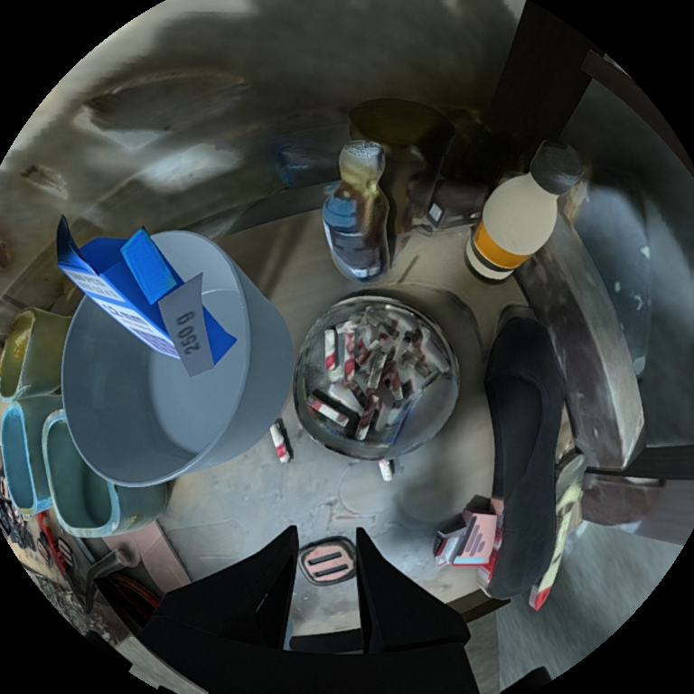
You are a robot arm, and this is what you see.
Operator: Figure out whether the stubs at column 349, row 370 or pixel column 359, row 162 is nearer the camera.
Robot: pixel column 359, row 162
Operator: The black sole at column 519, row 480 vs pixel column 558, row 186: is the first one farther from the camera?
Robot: Yes
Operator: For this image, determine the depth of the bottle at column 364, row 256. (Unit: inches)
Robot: 7
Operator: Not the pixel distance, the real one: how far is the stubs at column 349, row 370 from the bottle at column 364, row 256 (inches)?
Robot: 3
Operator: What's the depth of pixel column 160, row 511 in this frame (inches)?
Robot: 6
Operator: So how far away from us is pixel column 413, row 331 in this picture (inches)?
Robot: 8
